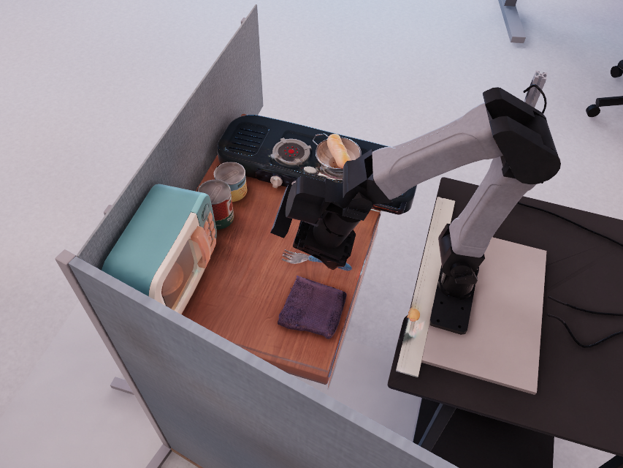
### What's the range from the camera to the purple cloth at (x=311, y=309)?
Roughly 105 centimetres

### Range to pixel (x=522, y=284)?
Roughly 110 centimetres

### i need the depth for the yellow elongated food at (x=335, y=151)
Roughly 119 centimetres

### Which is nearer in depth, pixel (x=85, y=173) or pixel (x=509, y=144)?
Pixel (x=509, y=144)

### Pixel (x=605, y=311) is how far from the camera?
Roughly 108 centimetres

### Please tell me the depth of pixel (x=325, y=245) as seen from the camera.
Roughly 98 centimetres

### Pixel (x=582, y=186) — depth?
Roughly 226 centimetres

